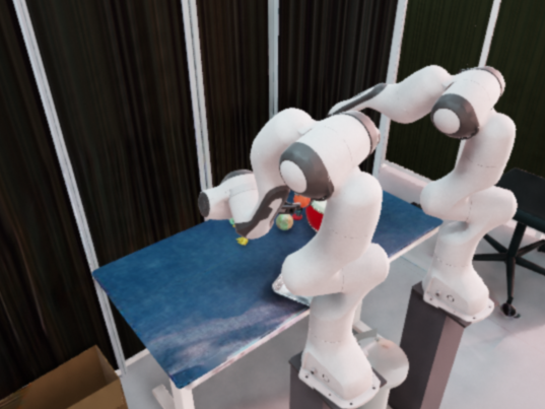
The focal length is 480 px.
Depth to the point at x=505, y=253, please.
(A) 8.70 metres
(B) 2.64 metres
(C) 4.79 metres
(B) 2.64 metres

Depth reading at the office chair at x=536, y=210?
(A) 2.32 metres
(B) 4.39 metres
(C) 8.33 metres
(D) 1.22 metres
(A) 2.32 metres

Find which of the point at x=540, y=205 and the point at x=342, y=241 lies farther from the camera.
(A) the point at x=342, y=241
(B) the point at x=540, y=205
(B) the point at x=540, y=205

